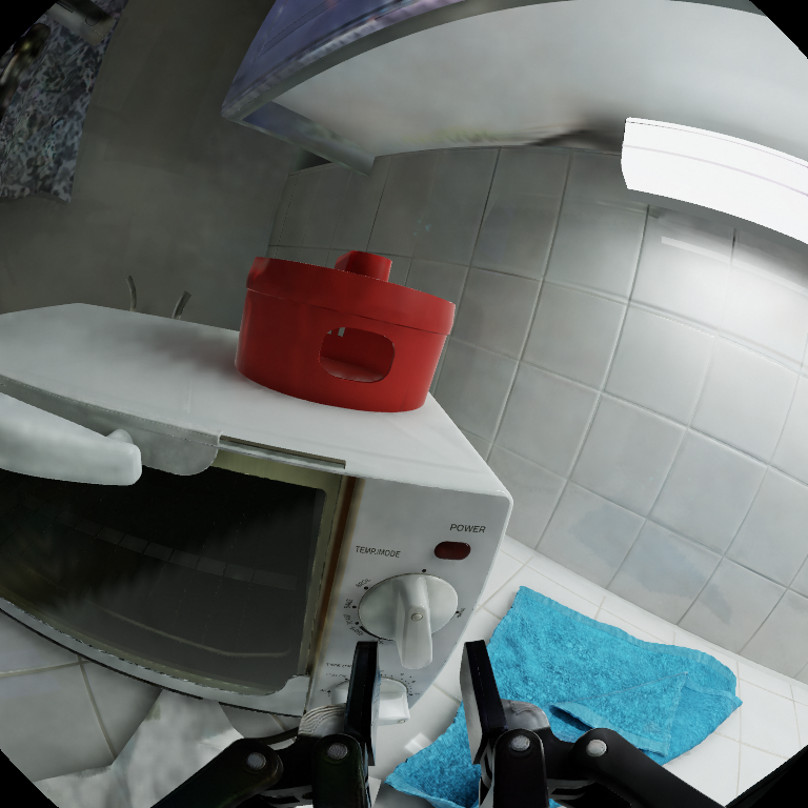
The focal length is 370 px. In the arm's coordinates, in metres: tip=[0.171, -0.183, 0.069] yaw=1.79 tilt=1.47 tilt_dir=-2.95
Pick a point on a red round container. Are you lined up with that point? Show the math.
Red round container: at (307, 309)
Where the gripper would land if lowered vertically: (352, 773)
Gap right in the picture ≈ -0.073 m
Gap up in the picture ≈ 0.084 m
Picture right, in the arm's axes = (cos(yaw), sin(yaw)) = (cos(1.79), sin(1.79)) = (-0.217, 0.976)
Picture up, in the arm's axes = (-sin(yaw), cos(yaw)) = (-0.976, -0.217)
Move = gap right × picture right + gap up × picture up = -0.073 × (-0.217, 0.976) + 0.084 × (-0.976, -0.217) = (-0.066, -0.089) m
Goal = tip + move = (0.171, -0.183) + (-0.066, -0.089) = (0.105, -0.272) m
Length of the move = √((-0.066)² + (-0.089)²) = 0.111 m
Lined up (within 0.02 m)? 0.111 ≥ 0.02, so no
